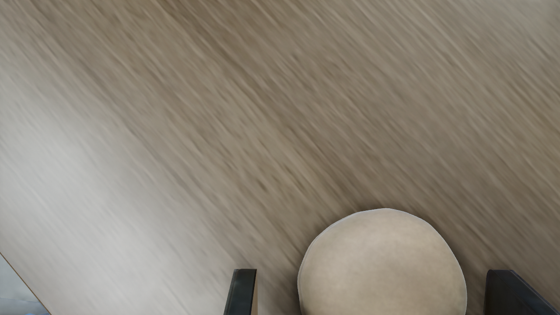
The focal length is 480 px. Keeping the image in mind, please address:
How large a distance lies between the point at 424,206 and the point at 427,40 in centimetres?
6.4

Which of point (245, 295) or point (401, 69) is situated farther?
point (401, 69)

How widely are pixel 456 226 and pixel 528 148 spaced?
0.041 metres

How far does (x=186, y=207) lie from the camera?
6.96 inches

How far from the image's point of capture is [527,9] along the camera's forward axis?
187 mm

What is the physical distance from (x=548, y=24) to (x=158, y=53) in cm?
15.3

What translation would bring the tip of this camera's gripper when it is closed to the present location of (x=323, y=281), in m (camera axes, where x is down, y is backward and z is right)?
(-0.005, 0.020, -0.016)

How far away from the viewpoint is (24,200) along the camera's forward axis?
17.8 centimetres

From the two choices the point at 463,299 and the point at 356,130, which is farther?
the point at 356,130

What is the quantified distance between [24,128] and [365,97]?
13.1 cm

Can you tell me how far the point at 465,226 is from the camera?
0.574 feet

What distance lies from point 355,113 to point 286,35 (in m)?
0.041

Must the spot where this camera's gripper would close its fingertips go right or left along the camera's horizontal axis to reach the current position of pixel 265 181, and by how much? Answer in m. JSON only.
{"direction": "left", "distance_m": 0.035}

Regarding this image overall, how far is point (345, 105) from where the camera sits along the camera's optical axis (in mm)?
182

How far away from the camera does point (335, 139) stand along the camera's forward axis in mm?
180

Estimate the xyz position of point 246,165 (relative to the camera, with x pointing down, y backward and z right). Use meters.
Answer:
(0.003, -0.179, -0.012)

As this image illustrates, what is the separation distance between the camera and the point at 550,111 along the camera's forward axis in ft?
0.593

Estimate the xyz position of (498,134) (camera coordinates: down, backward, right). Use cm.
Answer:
(-0.8, -18.0, 8.2)

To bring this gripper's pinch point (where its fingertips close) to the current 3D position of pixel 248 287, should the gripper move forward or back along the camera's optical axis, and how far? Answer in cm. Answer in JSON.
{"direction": "back", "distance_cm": 2.6}

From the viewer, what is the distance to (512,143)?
17.9 cm

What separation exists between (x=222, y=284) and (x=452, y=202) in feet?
0.294

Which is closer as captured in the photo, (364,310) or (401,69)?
(364,310)

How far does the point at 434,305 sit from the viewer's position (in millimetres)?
141

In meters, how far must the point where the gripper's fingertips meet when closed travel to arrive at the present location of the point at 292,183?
0.044

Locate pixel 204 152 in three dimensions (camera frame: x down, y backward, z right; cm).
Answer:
(-0.2, -18.0, -2.8)
